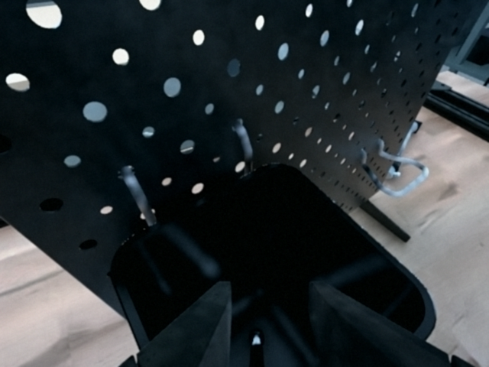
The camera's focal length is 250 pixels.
Estimate depth: point 157,191. (Unit: cm) A rough figure will do. Reply in plain English.

Maybe 11 centimetres.

How far off is point 170,232 from the hand's fingertips in cm? A rough figure will do. Reply in plain English.

Around 5 centimetres, I'd say.

Compute the lateral displacement of point 309,362 from the center of the fingertips. (Unit: cm) A rough figure will do. Reply in plain English.

4 centimetres right.

How far should you strafe to line up with point 157,191 in cm? A rough figure will do. Reply in plain English.

I'd say 4 centimetres left.

If I'm looking through this camera, how far away is point 309,362 in cm? A rough figure will do. Reply in plain English.

Around 18 centimetres.

